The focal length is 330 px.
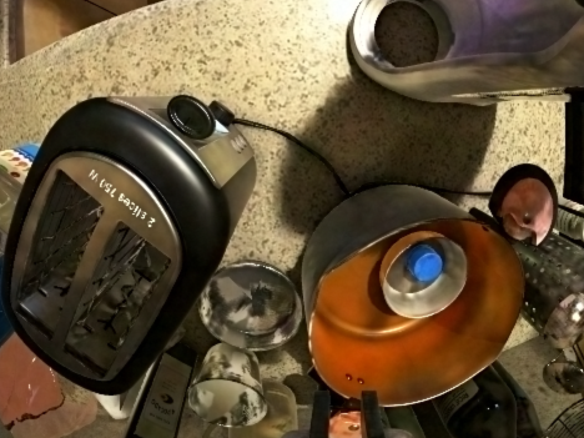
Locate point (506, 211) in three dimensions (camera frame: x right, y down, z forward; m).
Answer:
(0.170, -0.003, 0.227)

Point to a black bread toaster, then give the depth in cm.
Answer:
(107, 222), 17.8 cm

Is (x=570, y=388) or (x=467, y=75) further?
(x=570, y=388)

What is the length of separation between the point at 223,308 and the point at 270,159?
0.664 feet

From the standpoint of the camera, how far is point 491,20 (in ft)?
0.71

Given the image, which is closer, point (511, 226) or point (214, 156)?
point (214, 156)

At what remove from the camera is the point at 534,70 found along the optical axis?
12.1 centimetres

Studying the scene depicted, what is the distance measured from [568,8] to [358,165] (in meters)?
0.27

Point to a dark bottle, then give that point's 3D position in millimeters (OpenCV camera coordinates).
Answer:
[493, 423], at (206, 228, 265)

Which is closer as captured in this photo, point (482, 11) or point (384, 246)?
point (482, 11)

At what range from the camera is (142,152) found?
0.17 metres

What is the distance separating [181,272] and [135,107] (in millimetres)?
99

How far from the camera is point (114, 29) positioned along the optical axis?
0.30 metres

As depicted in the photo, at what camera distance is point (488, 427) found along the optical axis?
26.5 centimetres

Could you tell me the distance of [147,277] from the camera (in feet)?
1.20

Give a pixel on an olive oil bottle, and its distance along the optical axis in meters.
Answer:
(165,413), 0.318 meters

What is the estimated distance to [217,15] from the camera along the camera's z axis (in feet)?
1.01

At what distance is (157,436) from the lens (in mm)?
286

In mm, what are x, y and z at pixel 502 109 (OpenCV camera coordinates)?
(264, -137, 344)

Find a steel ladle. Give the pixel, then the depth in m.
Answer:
(572,313), 0.202 m

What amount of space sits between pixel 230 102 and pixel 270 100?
0.143ft
